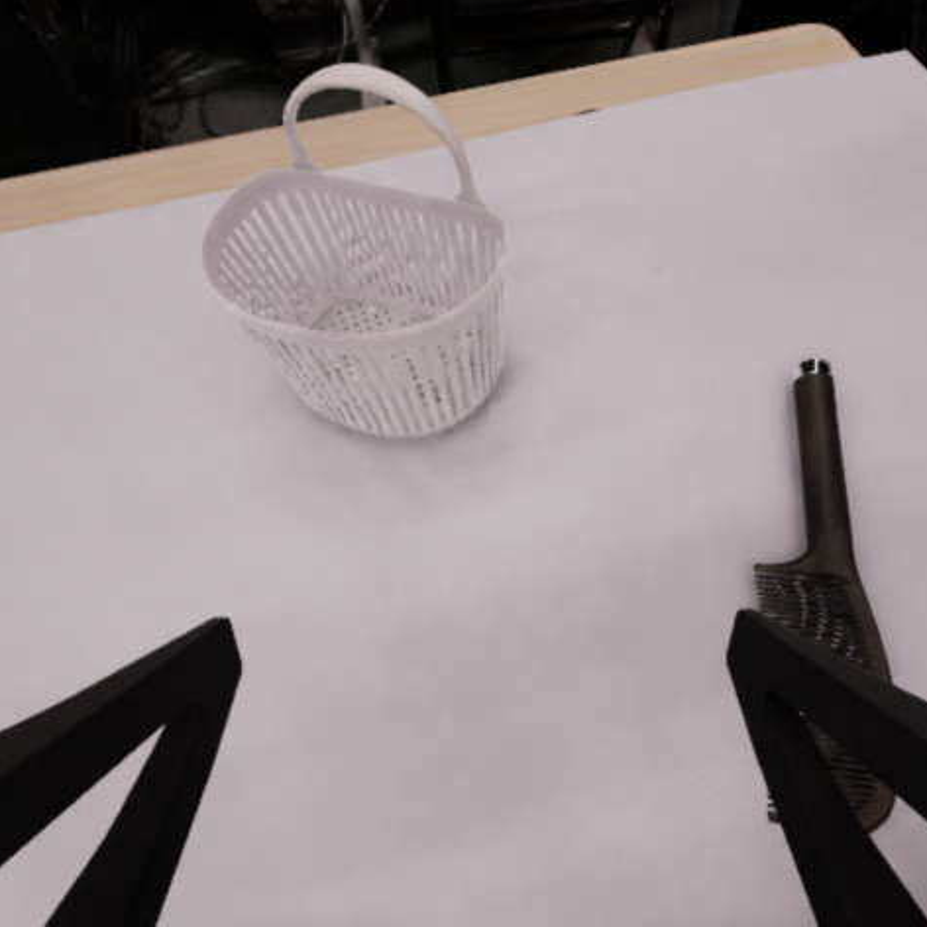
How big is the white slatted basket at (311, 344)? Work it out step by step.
Real size ≈ 14.9 cm
Edge pixels: (292, 160), (488, 394)
Apparent size = √((488 − 292)² + (394 − 160)²) = 305 px
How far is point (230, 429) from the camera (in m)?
0.309
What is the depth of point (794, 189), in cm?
36.6
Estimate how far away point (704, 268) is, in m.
0.341
